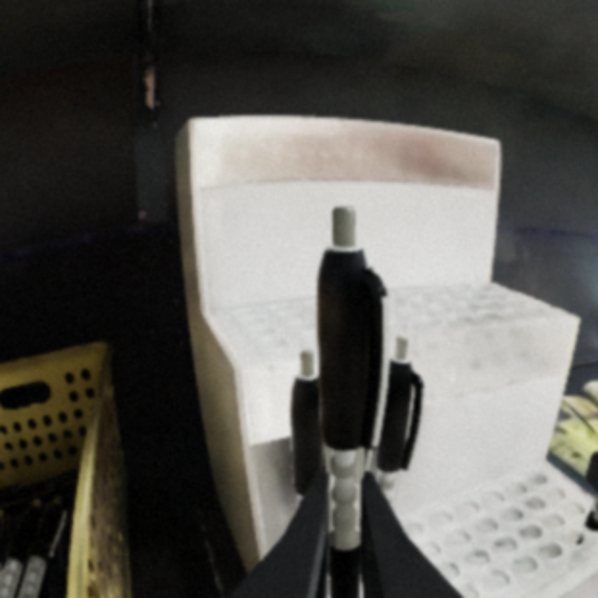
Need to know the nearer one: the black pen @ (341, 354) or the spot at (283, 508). the black pen @ (341, 354)
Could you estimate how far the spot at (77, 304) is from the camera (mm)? approx. 363 millimetres
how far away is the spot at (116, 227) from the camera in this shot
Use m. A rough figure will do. approx. 0.36 metres
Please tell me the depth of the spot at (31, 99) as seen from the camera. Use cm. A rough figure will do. approx. 31 centimetres
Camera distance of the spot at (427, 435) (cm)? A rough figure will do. approx. 19 centimetres
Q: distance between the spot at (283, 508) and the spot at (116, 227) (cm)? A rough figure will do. approx. 28 centimetres
